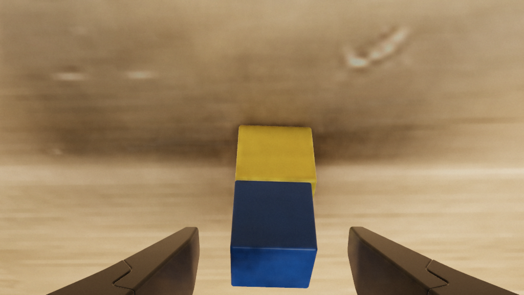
(1) For a 1 cm opening, is the blue cube seen at column 267, row 225 narrow enough? (Y/N)
Solution: N
